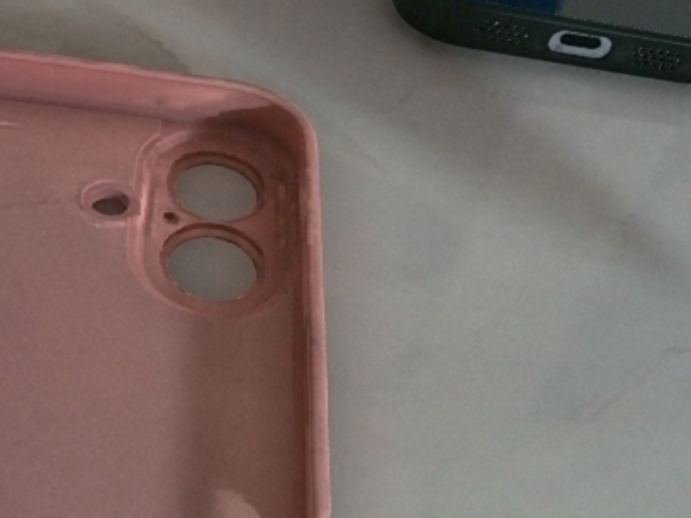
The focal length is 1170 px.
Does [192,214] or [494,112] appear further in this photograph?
[494,112]

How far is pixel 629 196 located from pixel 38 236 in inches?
4.20

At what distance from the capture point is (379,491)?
0.519 ft

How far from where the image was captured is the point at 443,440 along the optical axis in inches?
6.57

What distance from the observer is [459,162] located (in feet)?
0.70

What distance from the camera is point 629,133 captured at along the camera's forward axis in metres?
0.23

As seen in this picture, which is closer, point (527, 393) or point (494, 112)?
point (527, 393)

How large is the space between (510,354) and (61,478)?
0.07m

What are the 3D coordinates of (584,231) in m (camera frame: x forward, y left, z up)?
(0.206, -0.042, 0.005)

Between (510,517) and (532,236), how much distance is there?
0.192 feet

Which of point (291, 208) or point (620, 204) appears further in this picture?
point (620, 204)

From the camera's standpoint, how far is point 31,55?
0.19 meters

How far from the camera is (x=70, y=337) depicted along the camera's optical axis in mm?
161

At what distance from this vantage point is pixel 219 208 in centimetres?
19.1

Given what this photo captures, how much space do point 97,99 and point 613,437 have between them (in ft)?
0.33

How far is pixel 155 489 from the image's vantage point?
147mm

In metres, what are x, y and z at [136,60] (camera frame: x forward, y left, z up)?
(0.214, 0.038, 0.036)
